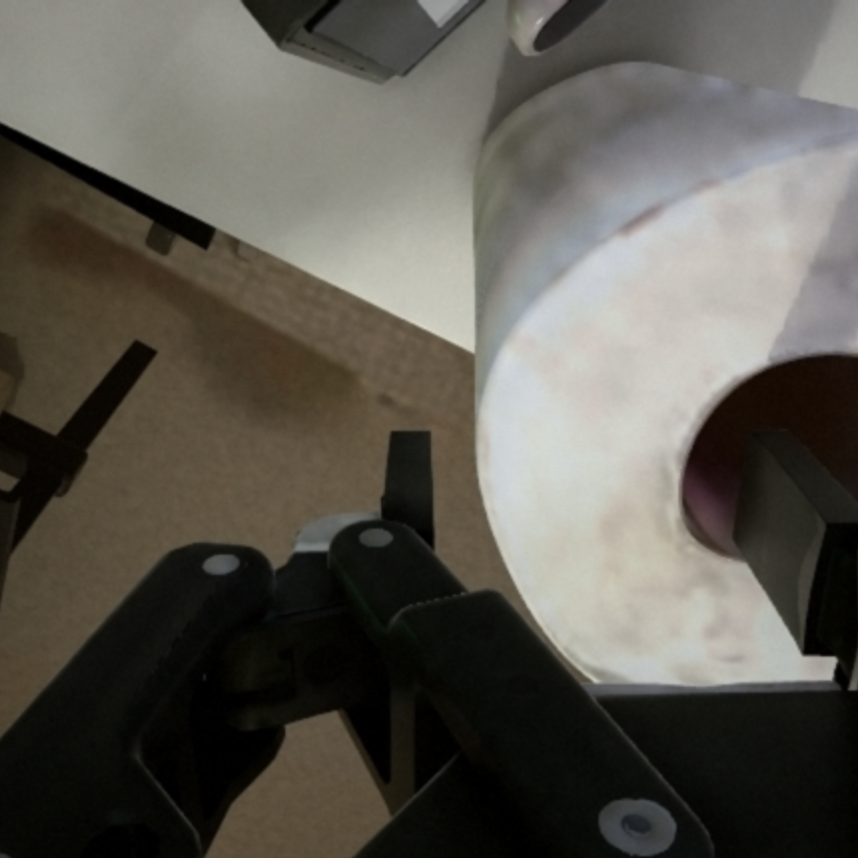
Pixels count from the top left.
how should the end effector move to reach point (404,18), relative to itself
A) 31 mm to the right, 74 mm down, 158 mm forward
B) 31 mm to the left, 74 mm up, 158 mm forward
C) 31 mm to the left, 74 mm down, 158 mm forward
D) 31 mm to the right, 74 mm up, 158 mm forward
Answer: B) 31 mm to the left, 74 mm up, 158 mm forward
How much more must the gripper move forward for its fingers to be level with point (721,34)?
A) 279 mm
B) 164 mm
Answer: A) 279 mm
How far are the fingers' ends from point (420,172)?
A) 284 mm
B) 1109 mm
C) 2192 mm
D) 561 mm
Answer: A) 284 mm
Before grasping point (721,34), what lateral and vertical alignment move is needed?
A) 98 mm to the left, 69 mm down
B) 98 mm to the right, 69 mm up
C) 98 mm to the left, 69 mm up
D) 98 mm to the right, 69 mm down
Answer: B) 98 mm to the right, 69 mm up
